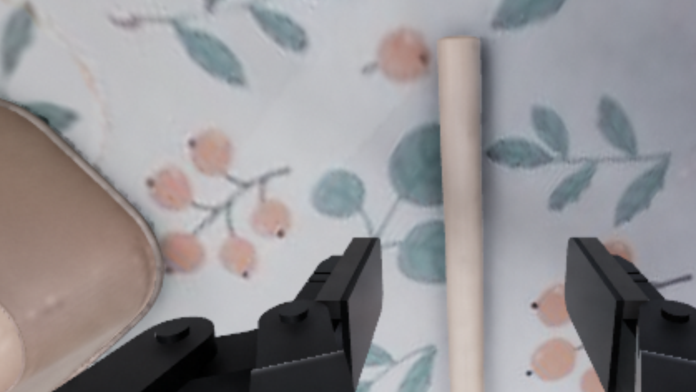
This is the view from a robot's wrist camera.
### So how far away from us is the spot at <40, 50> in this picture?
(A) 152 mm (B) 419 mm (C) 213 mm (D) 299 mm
C

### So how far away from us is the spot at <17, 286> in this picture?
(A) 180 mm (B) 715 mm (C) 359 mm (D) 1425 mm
A

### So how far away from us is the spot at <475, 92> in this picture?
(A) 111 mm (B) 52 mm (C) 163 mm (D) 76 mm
C

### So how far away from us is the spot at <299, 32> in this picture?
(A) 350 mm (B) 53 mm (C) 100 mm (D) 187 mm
D

